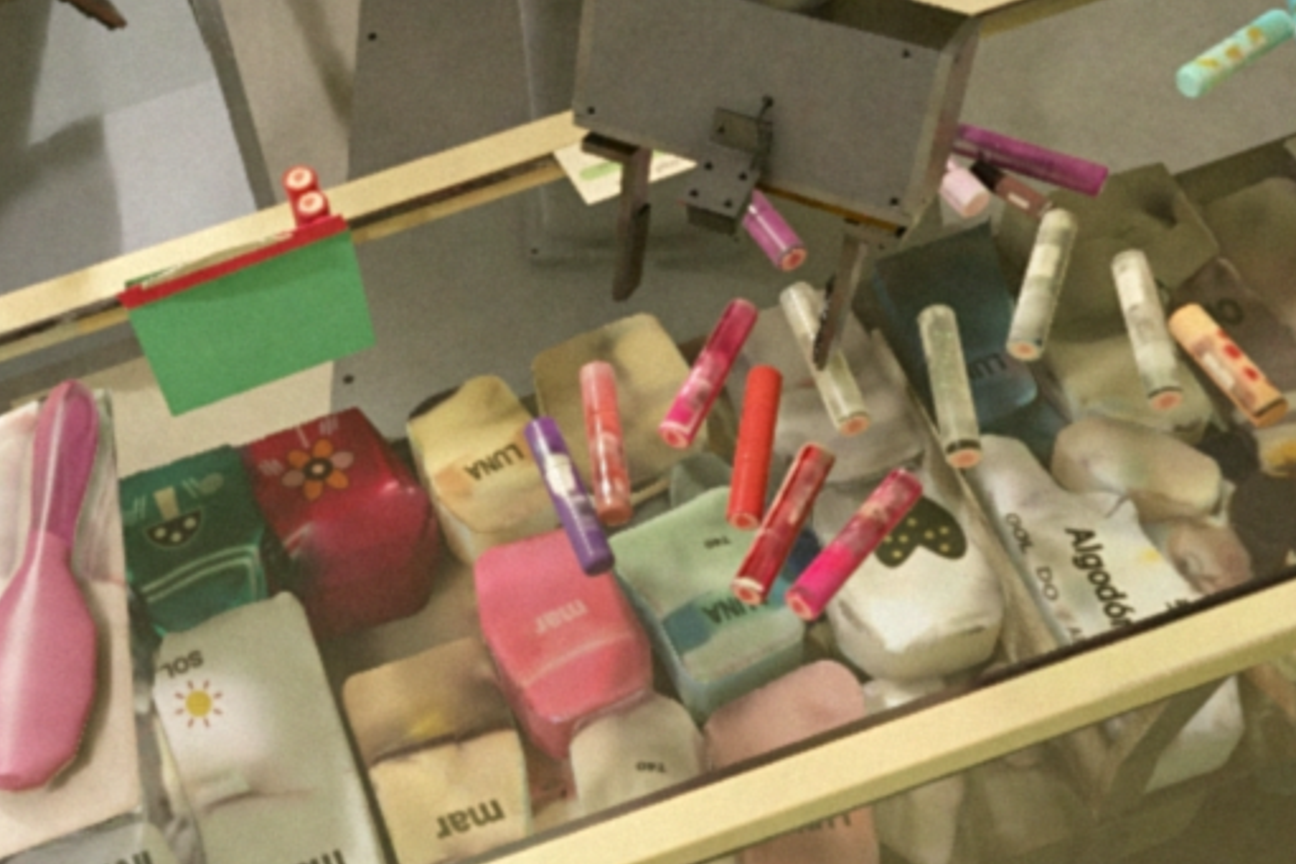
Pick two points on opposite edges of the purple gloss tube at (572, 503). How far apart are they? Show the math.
True size ~ 5.8 cm
Edge pixels: (556, 466), (602, 574)
Size in the image = sqrt((602 - 556)**2 + (574 - 466)**2) = 117 px
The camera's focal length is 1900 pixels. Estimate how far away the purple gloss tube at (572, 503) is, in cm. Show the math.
Distance from the camera = focal length * true size / size in the image = 1900 * 5.8 / 117 = 94.2 cm
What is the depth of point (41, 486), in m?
0.94
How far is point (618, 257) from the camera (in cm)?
92.8
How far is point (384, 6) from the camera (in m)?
1.84
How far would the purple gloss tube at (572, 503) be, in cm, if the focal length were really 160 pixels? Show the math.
Distance from the camera = focal length * true size / size in the image = 160 * 5.8 / 117 = 7.9 cm
